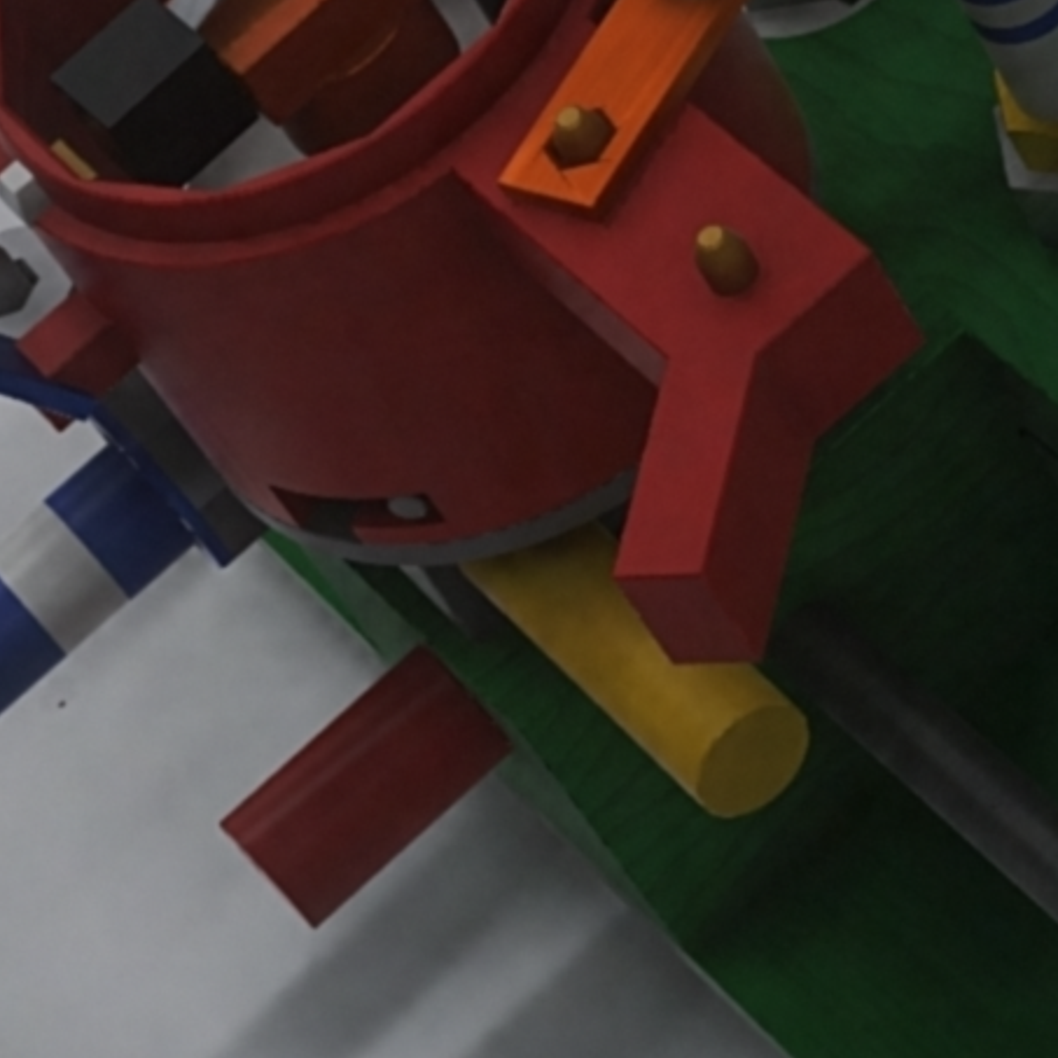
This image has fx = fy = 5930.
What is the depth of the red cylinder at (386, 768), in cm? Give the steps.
Actual size ≈ 3.3 cm
Endpoints: (264, 879), (469, 694)
Size in pixels = √((469 − 264)² + (879 − 694)²) = 276 px
Distance = focal length × actual size / size in pixels = 5930 × 3.3 / 276 = 70.9 cm
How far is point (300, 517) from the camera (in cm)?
67.6
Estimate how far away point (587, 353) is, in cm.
64.7
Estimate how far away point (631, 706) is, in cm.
65.5
